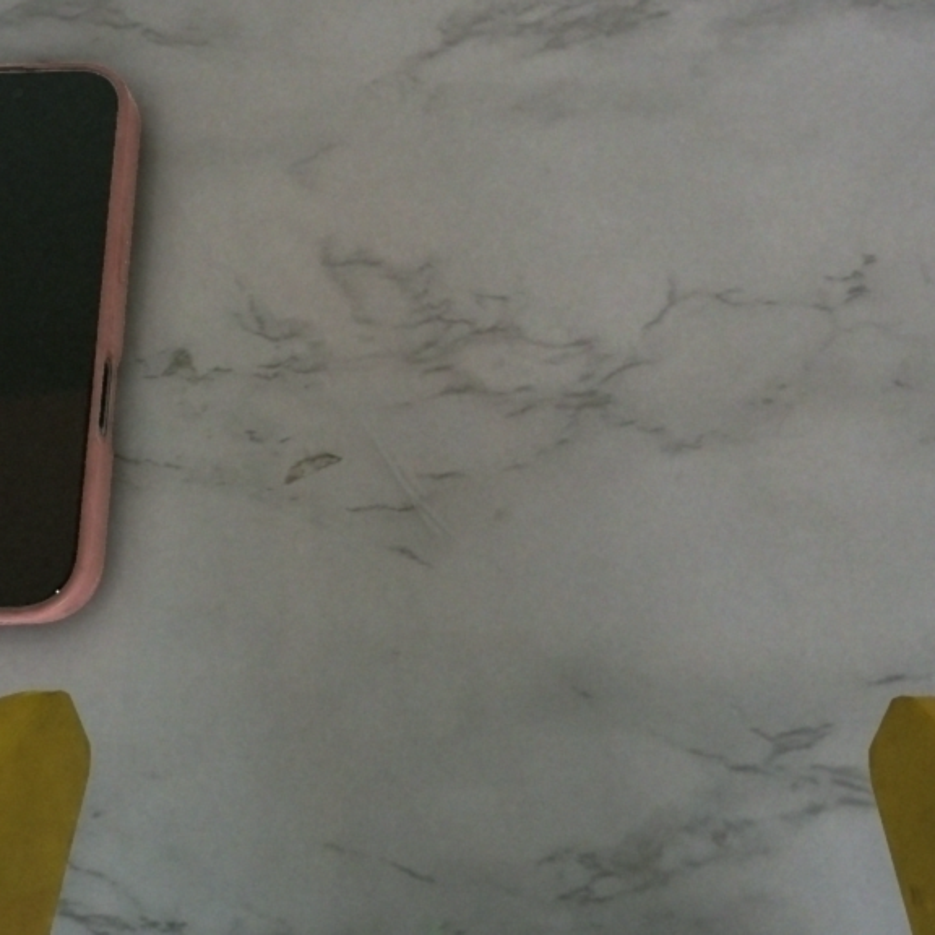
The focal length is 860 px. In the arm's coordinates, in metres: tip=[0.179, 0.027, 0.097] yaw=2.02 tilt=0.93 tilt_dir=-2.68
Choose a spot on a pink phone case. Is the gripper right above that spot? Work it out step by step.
Pink phone case: pixel (90, 526)
Going straight down, the gripper lands at: (474, 717)
Error right in the image ≈ -0.090 m
Error up in the image ≈ 0.042 m
Image right, in the arm's axes = (cos(yaw), sin(yaw)) = (cos(2.02), sin(2.02)) = (-0.434, 0.901)
Image up, in the arm's axes = (-sin(yaw), cos(yaw)) = (-0.901, -0.434)
Move = error right × image right + error up × image up = -0.090 × (-0.434, 0.901) + 0.042 × (-0.901, -0.434) = (0.001, -0.099) m
New position = tip + move = (0.179, 0.027) + (0.001, -0.099) = (0.180, -0.072) m
Length of the move = √(0.001² + (-0.099)²) = 0.099 m
Lined up (within 0.02 m)? 0.099 ≥ 0.02, so no
